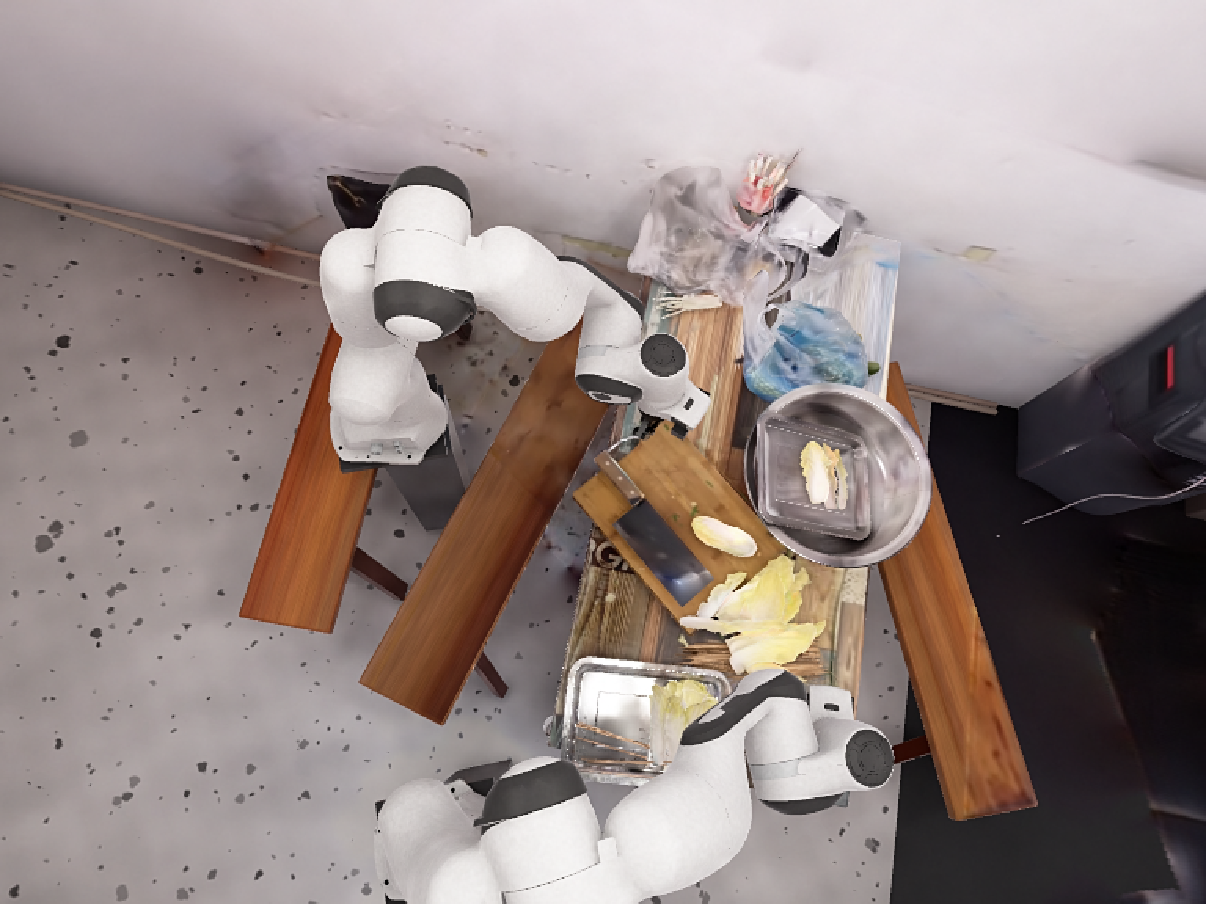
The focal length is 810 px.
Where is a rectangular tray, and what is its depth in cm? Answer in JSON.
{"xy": [778, 457], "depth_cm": 154.9}
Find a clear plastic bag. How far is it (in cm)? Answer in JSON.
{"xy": [713, 255], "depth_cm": 168.3}
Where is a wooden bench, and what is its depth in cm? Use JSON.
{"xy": [464, 565], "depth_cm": 181.0}
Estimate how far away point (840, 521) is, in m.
1.593
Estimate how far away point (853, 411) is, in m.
1.634
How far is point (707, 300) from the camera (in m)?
1.729
